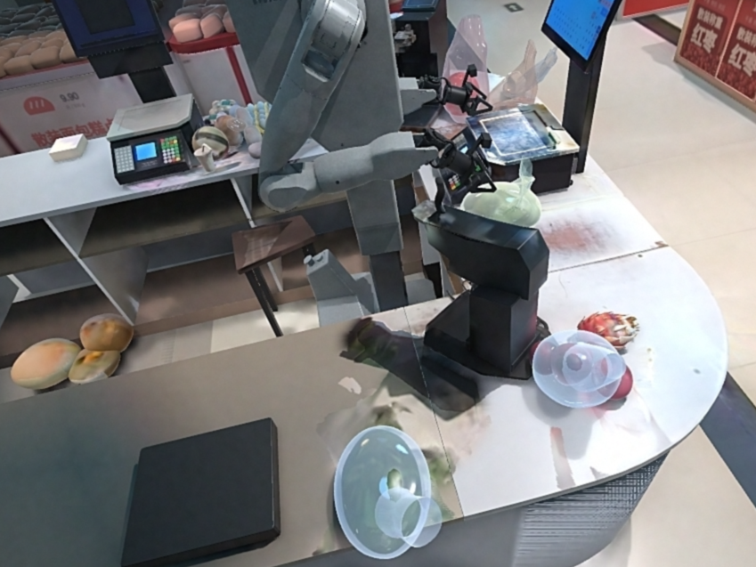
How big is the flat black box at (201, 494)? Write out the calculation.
Actual span ≈ 32.8 cm
Edge pixels: (130, 512), (278, 476)
Span in pixels = √((278 − 130)² + (512 − 476)²) = 152 px
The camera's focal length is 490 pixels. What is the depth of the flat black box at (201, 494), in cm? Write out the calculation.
Distance from the camera = focal length × actual span ÷ span in pixels = 490 × 32.8 ÷ 152 = 105.7 cm
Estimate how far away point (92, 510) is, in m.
1.132
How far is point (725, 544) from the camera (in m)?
1.660
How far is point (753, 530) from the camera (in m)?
1.678
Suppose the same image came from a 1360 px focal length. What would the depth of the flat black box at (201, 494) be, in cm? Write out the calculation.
Distance from the camera = focal length × actual span ÷ span in pixels = 1360 × 32.8 ÷ 152 = 293.5 cm
